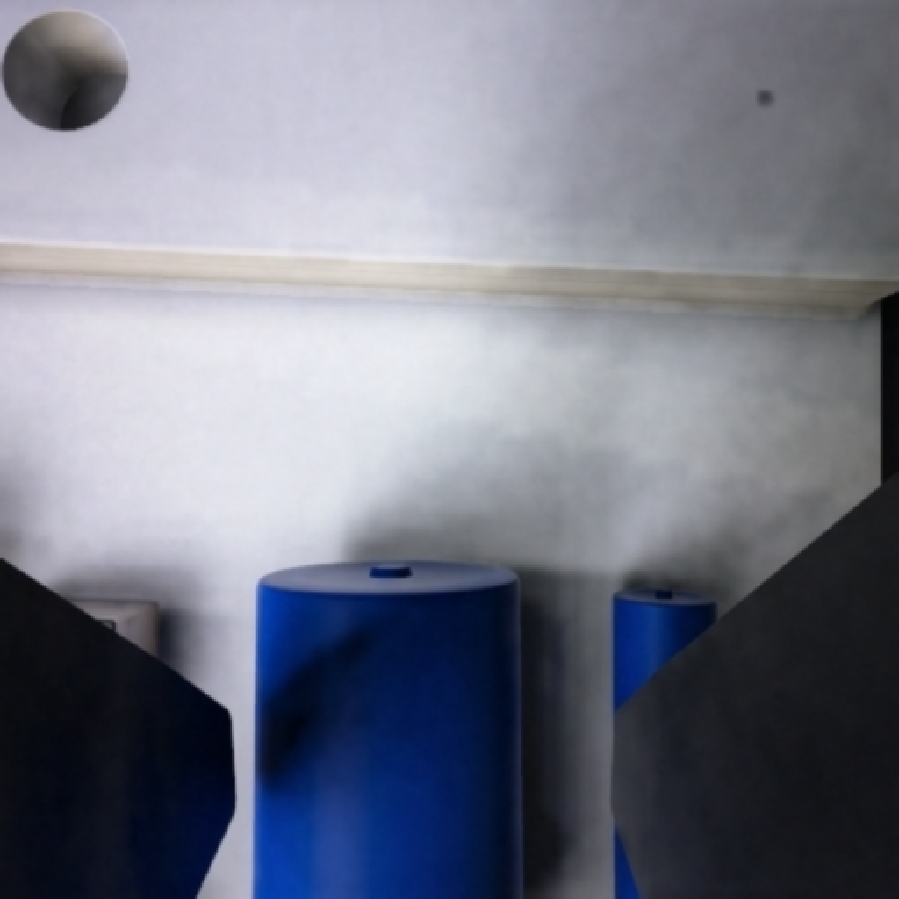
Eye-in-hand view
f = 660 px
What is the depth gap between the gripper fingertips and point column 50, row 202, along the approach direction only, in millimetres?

29 millimetres along the approach axis.

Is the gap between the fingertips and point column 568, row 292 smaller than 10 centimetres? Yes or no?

Yes

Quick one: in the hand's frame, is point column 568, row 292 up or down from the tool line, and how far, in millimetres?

The gripper should go 50 millimetres up.

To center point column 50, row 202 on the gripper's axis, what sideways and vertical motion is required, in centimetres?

Shift 5.1 centimetres left and 6.1 centimetres up.

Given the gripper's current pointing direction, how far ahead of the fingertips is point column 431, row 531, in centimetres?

Point column 431, row 531 is 3.3 centimetres ahead.

